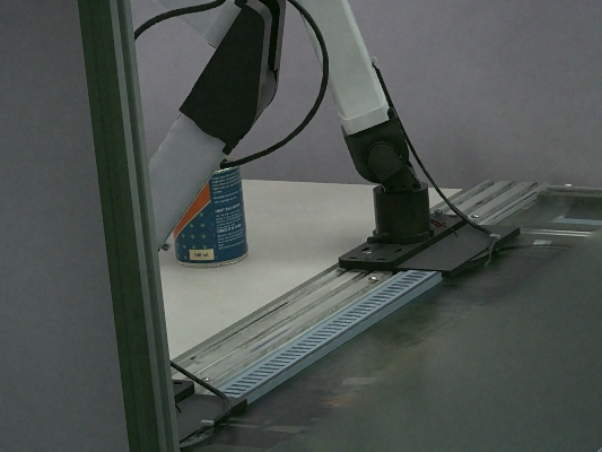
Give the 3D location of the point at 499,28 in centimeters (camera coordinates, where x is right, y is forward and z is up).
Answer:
(24.1, 336.8, 23.9)

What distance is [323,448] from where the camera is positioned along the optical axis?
8.369ft

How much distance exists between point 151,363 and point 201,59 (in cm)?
145.0

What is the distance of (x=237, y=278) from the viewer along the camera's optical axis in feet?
10.173

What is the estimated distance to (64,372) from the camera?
2.251 meters

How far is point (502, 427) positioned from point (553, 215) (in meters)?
0.745

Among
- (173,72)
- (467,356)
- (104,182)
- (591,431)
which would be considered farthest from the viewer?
(173,72)

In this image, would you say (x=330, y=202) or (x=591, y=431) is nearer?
(x=591, y=431)

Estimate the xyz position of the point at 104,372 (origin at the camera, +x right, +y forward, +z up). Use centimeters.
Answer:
(-15.8, 223.1, -11.8)

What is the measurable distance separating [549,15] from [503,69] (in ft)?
0.314

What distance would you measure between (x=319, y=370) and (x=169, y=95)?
3.063ft

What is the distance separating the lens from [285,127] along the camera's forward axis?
11.680 feet

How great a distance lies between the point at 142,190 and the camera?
7.096ft

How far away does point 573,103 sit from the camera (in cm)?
334.6

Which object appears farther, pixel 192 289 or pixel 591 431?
pixel 192 289

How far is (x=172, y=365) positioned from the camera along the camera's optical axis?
8.884 feet

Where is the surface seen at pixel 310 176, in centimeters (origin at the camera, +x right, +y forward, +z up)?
(1.2, 356.1, 6.3)

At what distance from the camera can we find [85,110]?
2171mm

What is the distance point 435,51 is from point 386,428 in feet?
3.056

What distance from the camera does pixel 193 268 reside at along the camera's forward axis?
3.159 metres

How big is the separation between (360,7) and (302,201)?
25.8 centimetres

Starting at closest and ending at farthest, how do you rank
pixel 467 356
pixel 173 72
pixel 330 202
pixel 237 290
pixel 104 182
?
pixel 104 182 → pixel 467 356 → pixel 237 290 → pixel 330 202 → pixel 173 72

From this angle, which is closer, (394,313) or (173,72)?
(394,313)
